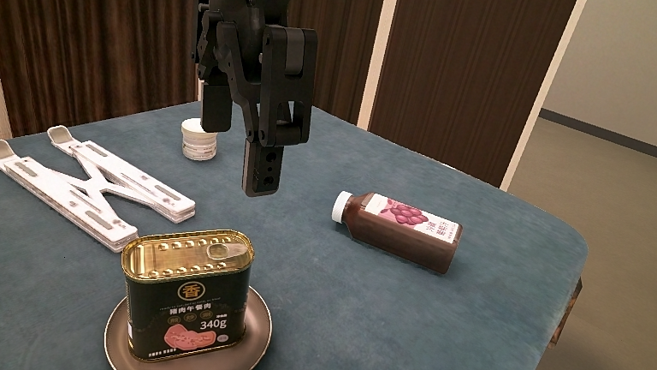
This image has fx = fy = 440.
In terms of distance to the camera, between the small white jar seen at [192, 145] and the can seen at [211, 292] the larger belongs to the small white jar.
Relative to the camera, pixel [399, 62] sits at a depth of 130.6 cm.
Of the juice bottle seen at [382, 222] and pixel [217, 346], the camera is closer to pixel [217, 346].
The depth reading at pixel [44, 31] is 95.2 cm.
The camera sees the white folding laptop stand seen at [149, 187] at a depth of 55.4 cm.
